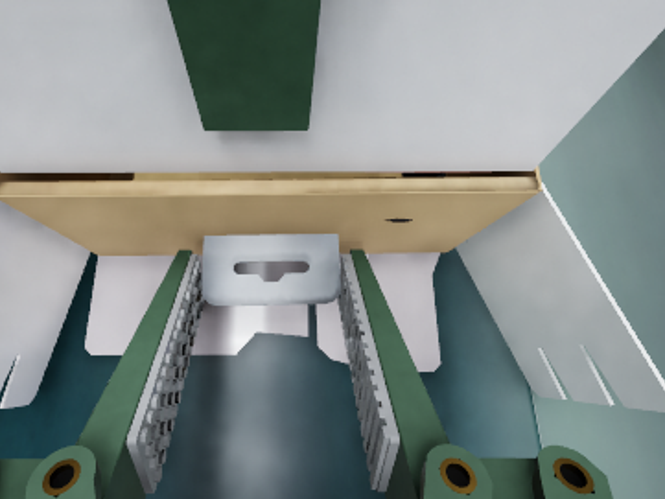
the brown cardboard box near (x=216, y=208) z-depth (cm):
11
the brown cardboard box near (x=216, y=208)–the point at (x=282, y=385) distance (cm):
8
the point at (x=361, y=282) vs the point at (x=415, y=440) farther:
point at (x=361, y=282)
